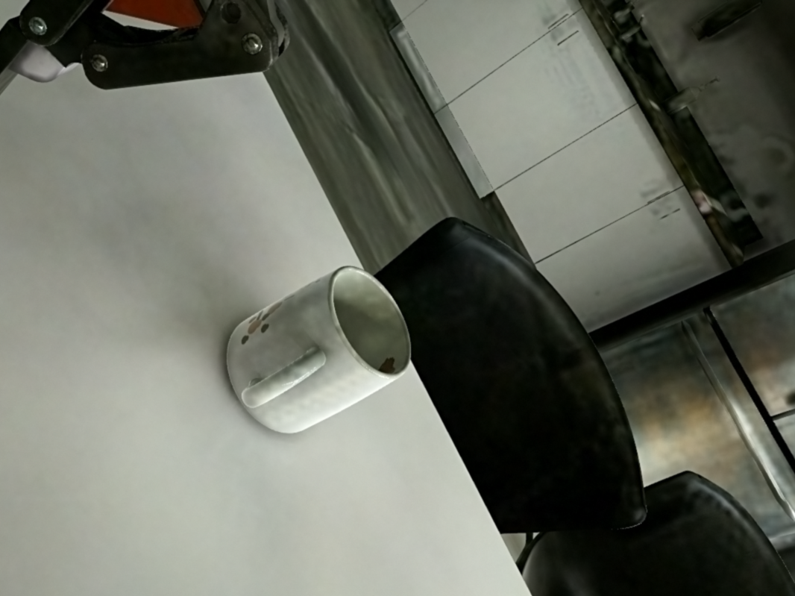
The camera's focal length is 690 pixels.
Prompt: Test: the white mug near [292, 385] width greater than 5in? Yes or no?
Response: No

Prompt: how far away is the white mug near [292, 385] from the camera in this shot
No need to be exact.
Response: In camera coordinates, the white mug near [292, 385] has a depth of 17in.

Prompt: Give me a length estimate for the white mug near [292, 385]. No need to be exact.
Response: Taking its longest dimension, the white mug near [292, 385] measures about 5in.

